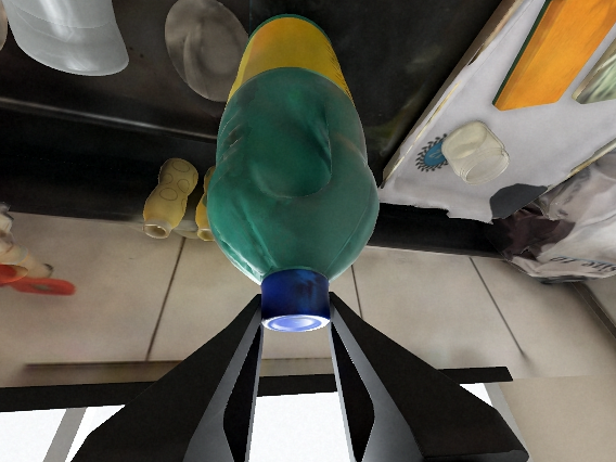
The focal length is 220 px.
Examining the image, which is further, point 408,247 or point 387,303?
point 408,247

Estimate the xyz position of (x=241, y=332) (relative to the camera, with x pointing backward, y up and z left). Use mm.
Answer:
(-70, -34, 22)

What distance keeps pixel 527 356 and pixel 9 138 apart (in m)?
0.930

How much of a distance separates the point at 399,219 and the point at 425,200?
80mm

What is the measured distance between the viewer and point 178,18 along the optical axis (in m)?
0.333

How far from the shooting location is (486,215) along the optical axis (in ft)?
1.527

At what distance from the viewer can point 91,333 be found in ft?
0.853

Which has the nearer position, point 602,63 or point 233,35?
point 602,63

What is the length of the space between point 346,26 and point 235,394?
35.1 centimetres

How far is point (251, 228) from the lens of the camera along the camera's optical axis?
0.099 meters

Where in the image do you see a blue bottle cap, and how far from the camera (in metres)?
(284, 292), 0.093 metres

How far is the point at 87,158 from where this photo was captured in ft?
1.204

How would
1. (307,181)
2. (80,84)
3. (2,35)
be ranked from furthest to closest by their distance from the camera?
(80,84)
(2,35)
(307,181)

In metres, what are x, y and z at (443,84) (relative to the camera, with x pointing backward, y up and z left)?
(-0.316, 0.197, -0.183)

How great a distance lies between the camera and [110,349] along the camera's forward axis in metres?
0.255

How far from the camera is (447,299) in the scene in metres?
0.427

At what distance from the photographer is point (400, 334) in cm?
36.0

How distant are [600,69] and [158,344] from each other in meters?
0.647
